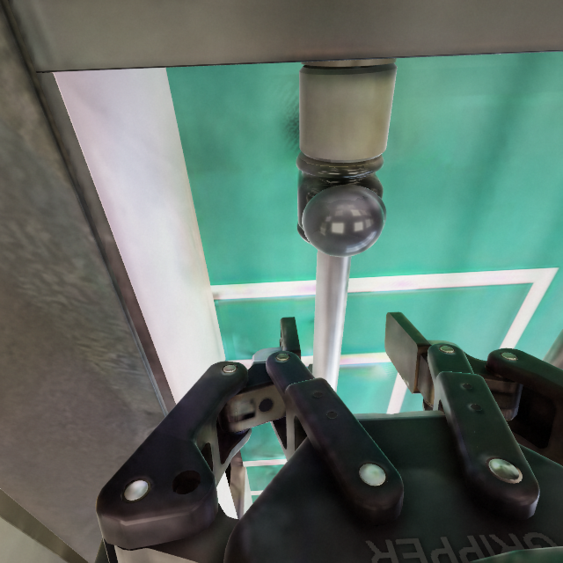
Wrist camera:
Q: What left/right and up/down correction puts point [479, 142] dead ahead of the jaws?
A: right by 92 millimeters; up by 93 millimeters
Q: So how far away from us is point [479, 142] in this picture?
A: about 203 millimeters
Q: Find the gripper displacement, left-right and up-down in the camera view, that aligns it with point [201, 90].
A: left by 70 millimeters; up by 117 millimeters
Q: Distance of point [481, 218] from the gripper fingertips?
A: about 144 millimeters
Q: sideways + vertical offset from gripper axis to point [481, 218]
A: right by 112 millimeters; up by 45 millimeters
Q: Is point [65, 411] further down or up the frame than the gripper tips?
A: down
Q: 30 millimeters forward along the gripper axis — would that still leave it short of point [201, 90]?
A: yep
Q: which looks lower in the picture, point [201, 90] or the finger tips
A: the finger tips
